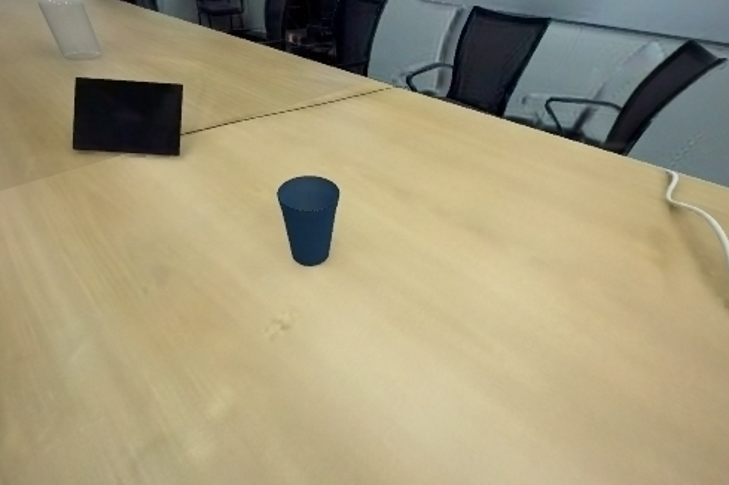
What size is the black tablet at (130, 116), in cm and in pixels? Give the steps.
Real span ≈ 23.6 cm
Edge pixels: (74, 113), (181, 119)
Span in the image = √((181 − 74)² + (119 − 113)²) = 107 px
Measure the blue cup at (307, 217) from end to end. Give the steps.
Real span ≈ 13.7 cm
Edge pixels: (307, 175), (307, 266)
Span in the image = 266 − 175 = 91 px
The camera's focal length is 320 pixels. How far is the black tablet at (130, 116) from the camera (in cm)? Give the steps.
Depth = focal length × real span ÷ span in the image = 320 × 23.6 ÷ 107 = 70.6 cm
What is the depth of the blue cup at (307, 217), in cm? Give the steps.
Depth = focal length × real span ÷ span in the image = 320 × 13.7 ÷ 91 = 48.2 cm
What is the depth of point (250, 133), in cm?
83.9
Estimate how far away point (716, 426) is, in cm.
34.6
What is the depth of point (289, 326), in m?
0.41
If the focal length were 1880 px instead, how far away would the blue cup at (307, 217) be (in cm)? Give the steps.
Depth = focal length × real span ÷ span in the image = 1880 × 13.7 ÷ 91 = 283.0 cm
